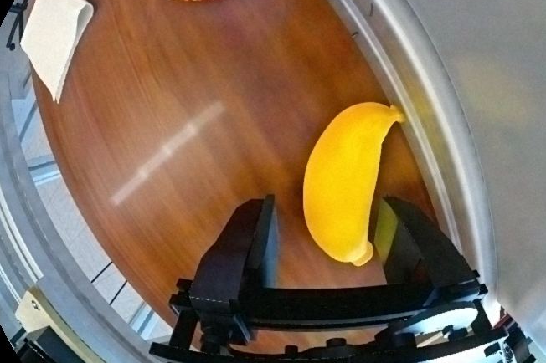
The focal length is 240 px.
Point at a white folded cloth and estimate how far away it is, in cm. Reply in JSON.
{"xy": [54, 91], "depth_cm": 8.5}
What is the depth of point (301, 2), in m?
0.091
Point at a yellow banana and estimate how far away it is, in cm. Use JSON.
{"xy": [347, 191], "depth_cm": 8.4}
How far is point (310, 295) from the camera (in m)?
0.060
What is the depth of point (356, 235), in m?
0.091
